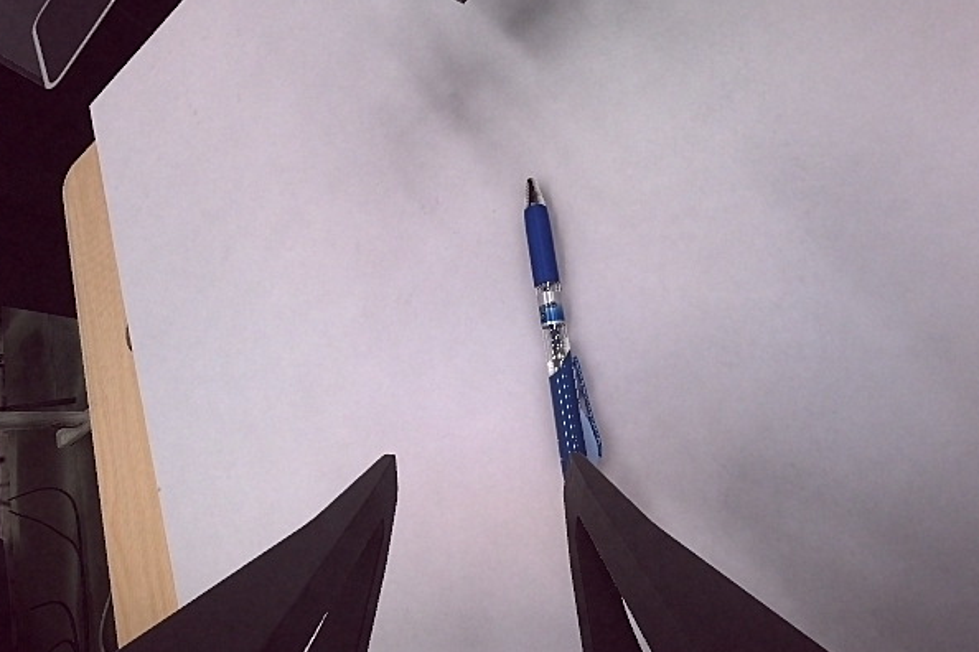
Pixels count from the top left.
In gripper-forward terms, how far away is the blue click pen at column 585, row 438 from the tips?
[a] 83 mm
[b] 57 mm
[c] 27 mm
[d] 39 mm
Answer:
b
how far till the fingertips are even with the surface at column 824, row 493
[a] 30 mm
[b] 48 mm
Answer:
a
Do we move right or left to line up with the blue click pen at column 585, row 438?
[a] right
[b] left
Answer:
a
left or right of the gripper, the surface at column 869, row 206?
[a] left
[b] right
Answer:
b
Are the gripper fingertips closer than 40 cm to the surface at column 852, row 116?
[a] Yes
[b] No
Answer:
a
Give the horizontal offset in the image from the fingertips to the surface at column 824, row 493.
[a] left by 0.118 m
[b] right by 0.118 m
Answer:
b
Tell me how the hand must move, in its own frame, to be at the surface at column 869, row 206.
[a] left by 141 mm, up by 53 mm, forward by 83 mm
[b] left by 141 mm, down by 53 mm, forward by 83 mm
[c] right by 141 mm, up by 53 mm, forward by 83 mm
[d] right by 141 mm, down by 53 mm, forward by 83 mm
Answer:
c
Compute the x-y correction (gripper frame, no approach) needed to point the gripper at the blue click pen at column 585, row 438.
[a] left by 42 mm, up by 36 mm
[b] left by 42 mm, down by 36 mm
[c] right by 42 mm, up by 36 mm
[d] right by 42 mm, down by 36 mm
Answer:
d
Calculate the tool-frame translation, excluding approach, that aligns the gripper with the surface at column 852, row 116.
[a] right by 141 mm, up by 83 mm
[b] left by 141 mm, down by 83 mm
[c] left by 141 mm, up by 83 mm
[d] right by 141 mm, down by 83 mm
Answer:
a
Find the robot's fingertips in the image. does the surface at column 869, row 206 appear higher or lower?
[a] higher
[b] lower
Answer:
a
